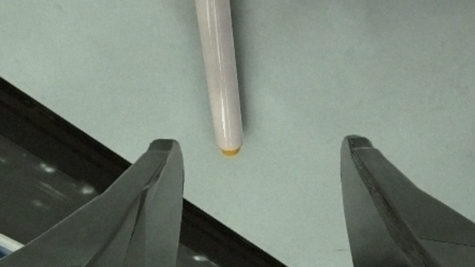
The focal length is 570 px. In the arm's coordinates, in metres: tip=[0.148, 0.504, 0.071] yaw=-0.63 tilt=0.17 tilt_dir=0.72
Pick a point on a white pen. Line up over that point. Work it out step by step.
White pen: pixel (209, 12)
Spot straight below the gripper: (256, 35)
Offset right in the image ≈ -0.012 m
Offset up in the image ≈ 0.018 m
Image right, in the arm's axes = (cos(yaw), sin(yaw)) = (cos(-0.63), sin(-0.63)) = (0.808, -0.589)
Image up, in the arm's axes = (-sin(yaw), cos(yaw)) = (0.589, 0.808)
Move = offset right × image right + offset up × image up = -0.012 × (0.808, -0.589) + 0.018 × (0.589, 0.808) = (0.001, 0.022) m
Goal = tip + move = (0.148, 0.504) + (0.001, 0.022) = (0.149, 0.526) m
Distance to move = √(0.001² + 0.022²) = 0.022 m
Lined up before moving (within 0.02 m)? 0.022 ≥ 0.02, so no
